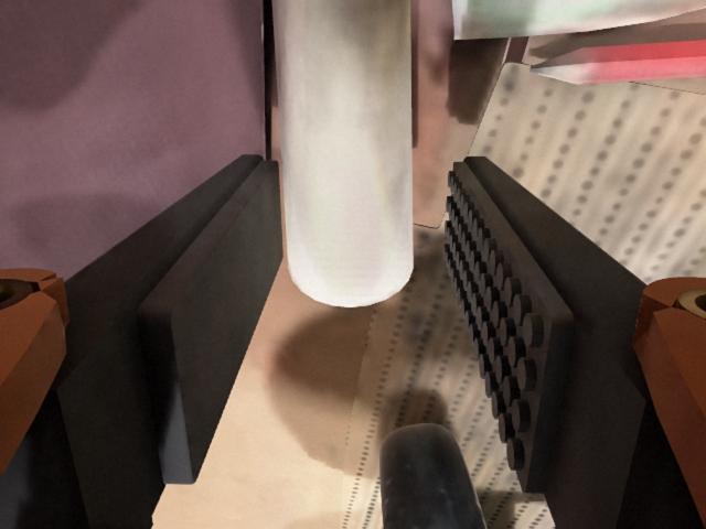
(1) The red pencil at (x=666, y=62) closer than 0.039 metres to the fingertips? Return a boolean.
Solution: False
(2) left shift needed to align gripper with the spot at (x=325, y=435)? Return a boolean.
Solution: True
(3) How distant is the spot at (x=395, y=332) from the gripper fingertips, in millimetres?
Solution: 78 millimetres, roughly.
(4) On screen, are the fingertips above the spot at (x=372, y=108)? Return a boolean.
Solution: False.
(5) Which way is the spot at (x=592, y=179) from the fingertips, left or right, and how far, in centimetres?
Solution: Just about 5.5 centimetres right.
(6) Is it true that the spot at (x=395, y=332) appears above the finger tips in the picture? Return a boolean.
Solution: False.
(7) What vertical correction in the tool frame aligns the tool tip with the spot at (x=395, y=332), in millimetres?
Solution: Move the gripper 56 millimetres down.
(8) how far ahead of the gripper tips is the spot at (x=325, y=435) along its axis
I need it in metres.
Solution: 0.076 metres forward.
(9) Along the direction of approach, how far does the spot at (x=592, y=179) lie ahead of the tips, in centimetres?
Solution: Close to 3.0 centimetres.
